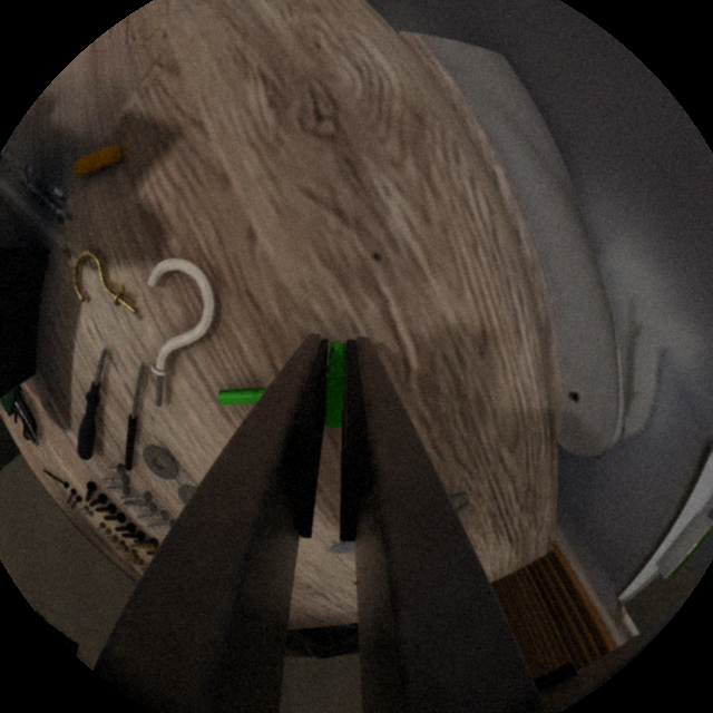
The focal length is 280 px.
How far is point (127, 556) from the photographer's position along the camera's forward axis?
0.530 ft

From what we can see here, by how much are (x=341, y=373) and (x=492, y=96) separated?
136 mm

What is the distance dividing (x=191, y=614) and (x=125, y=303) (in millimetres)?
131

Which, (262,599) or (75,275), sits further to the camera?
(75,275)

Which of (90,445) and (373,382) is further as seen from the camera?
(90,445)

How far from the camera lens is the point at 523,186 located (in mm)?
84

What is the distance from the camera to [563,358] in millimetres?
106

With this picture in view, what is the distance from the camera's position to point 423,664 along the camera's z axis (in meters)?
0.01

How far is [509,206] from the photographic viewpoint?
0.09m

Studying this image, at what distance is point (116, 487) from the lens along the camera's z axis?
0.13m

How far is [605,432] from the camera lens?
10.7 centimetres

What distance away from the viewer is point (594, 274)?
9.5cm

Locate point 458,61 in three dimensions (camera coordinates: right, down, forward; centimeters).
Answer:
(4.5, -13.0, 7.0)

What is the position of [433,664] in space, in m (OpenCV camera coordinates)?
(0.005, 0.019, 0.010)

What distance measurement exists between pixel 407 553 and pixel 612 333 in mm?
151

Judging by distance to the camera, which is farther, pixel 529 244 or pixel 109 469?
pixel 109 469
